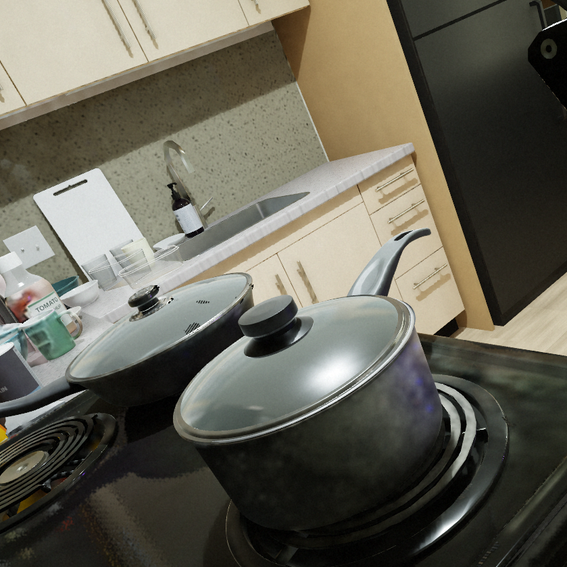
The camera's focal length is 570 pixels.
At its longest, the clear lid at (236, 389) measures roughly 186 millimetres.
